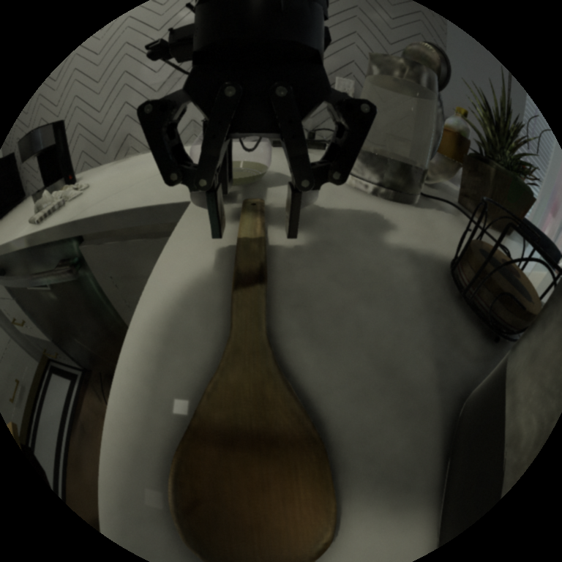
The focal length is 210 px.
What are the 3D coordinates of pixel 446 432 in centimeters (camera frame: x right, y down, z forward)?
(8.8, 8.0, 6.9)

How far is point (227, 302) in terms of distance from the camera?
129mm

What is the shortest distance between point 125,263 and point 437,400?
0.44 meters

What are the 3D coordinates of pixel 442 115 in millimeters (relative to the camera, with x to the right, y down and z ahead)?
(315, -323, 240)

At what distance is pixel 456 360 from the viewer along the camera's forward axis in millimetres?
101

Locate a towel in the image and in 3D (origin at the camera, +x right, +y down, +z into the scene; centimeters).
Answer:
(50,209), at (-50.1, -15.5, 24.9)

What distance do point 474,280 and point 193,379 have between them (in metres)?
0.20

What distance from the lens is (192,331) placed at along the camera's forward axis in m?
0.11

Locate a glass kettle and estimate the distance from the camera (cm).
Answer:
(398, 161), 24.8 cm

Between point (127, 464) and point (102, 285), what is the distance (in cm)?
42.8

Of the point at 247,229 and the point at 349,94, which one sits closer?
the point at 247,229

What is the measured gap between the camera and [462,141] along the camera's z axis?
33.5 cm

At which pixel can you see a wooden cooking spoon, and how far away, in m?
[284,489], 0.053 m

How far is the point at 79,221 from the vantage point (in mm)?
225

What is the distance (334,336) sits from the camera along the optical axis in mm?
115

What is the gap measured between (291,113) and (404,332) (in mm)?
144

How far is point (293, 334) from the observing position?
0.378 feet

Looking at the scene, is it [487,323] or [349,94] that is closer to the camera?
[487,323]

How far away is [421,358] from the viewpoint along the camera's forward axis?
104mm

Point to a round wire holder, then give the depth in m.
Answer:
[452, 269], 0.151 m

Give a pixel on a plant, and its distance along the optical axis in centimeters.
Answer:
[483,180], 29.0 centimeters

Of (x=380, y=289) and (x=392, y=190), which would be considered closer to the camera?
(x=380, y=289)
